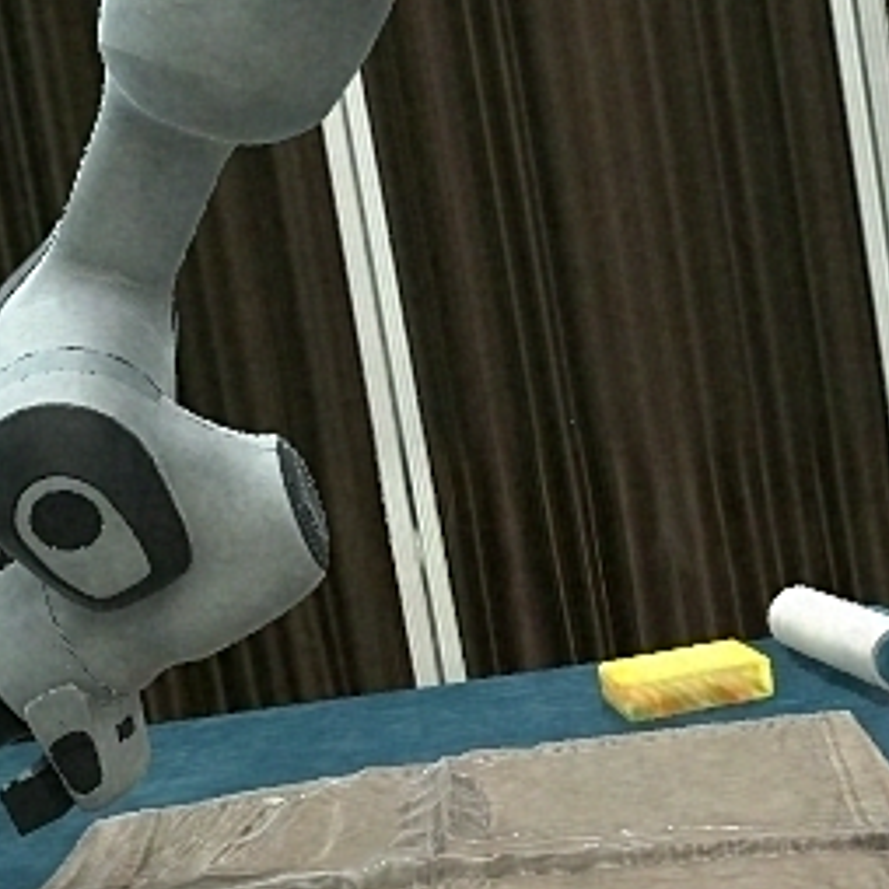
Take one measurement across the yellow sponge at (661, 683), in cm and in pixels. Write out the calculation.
Real span ≈ 11.5 cm
Endpoints: (602, 695), (769, 664)
Span in pixels = √((769 - 602)² + (695 - 664)²) = 170 px
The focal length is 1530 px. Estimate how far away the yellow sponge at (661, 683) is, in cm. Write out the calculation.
Distance = focal length × real span / span in pixels = 1530 × 11.5 / 170 = 103.5 cm
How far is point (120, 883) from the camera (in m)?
0.889
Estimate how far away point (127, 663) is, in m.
0.745
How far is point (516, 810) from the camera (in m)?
0.881
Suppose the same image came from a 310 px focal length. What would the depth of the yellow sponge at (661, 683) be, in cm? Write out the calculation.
Distance = focal length × real span / span in pixels = 310 × 11.5 / 170 = 21.0 cm
